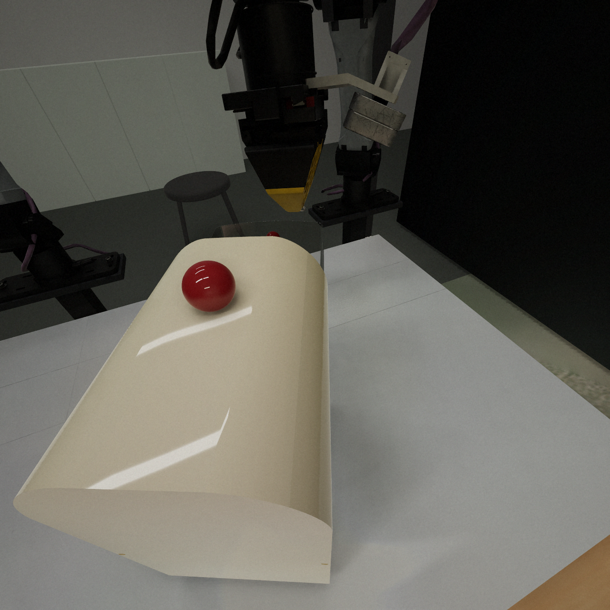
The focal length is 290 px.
Q1. How much farther off is the surface at (234,528) than the cream dome topped box at pixel (162,477)?
A) 0.8 centimeters
B) 0.4 centimeters
C) 2.4 centimeters
D) 1.4 centimeters
A1. C) 2.4 centimeters

Q2. Give me the range from the camera to the surface at (188,423).
A) 16.9 centimeters
B) 28.1 centimeters
C) 10.2 centimeters
A2. C) 10.2 centimeters

Q3. Compared with the surface at (319,305), is the surface at (360,12) farther from the camera?
A) No
B) Yes
A3. B) Yes

